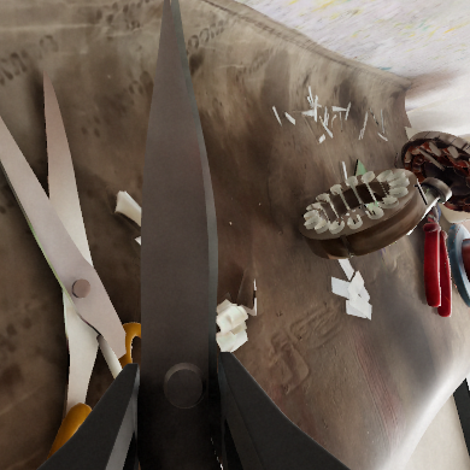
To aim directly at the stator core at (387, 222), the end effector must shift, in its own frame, down.
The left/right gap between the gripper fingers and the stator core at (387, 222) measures 0.146 meters right.
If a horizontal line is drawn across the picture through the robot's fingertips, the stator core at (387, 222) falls above it.
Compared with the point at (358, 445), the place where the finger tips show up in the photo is higher.
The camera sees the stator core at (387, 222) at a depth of 0.308 meters.
